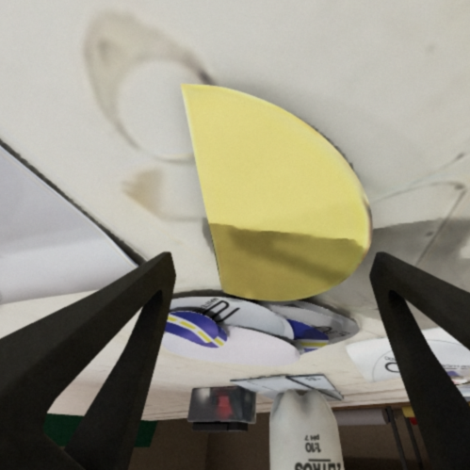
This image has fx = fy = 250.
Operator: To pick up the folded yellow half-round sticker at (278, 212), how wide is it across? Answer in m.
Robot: 0.057
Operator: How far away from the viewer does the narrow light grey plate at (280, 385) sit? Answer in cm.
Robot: 41.8
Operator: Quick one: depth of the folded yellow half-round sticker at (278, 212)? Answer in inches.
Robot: 3.8
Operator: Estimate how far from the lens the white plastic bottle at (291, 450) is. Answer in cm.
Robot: 37.2
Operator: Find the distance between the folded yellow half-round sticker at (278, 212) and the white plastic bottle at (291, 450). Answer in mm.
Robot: 453
